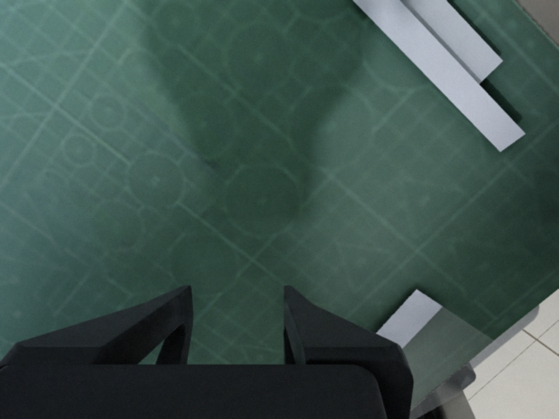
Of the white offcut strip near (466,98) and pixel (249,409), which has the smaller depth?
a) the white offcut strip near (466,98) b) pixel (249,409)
b) pixel (249,409)
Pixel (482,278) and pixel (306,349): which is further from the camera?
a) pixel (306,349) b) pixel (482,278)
b) pixel (482,278)
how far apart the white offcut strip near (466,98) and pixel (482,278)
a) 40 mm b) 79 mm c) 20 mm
b) 79 mm
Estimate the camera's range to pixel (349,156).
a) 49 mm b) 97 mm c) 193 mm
c) 193 mm
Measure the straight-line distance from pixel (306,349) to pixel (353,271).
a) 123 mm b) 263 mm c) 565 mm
a) 123 mm
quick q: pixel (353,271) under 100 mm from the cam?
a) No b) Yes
a) No
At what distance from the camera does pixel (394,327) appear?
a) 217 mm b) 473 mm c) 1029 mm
a) 217 mm
